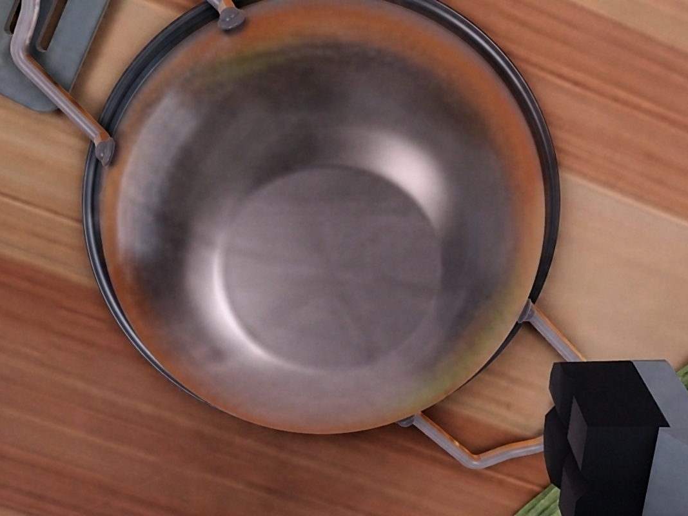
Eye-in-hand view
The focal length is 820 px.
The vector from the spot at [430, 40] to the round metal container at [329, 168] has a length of 32 mm.
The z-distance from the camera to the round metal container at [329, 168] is 137 mm.
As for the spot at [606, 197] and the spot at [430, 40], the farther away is the spot at [606, 197].
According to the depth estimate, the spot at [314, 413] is 157 mm from the camera.
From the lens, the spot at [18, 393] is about 183 mm away.
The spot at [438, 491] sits 196 mm from the camera.
